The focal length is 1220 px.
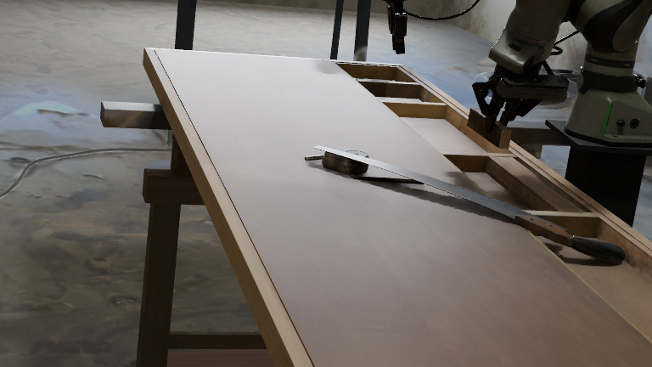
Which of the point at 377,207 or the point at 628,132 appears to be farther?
the point at 628,132

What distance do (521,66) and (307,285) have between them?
0.627 m

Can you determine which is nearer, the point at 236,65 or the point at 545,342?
the point at 545,342

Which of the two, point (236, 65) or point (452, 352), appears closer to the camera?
point (452, 352)

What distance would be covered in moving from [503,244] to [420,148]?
0.543 m

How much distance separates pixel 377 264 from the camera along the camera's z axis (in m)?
1.727

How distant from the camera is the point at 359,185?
2.093 m

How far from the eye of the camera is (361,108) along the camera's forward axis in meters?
2.669

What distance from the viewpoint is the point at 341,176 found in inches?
84.09

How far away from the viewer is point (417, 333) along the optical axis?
1509 millimetres

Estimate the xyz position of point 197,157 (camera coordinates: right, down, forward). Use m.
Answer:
(-0.228, -0.046, 2.158)

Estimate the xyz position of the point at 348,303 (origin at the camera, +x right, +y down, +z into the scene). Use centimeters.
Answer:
(2.9, 15.6, 157.6)

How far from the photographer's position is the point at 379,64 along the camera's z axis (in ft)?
10.558

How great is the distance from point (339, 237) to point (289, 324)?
344 mm

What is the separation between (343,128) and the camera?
247.1 centimetres

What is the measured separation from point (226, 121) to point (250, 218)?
0.592m

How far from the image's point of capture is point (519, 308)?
162.6 cm
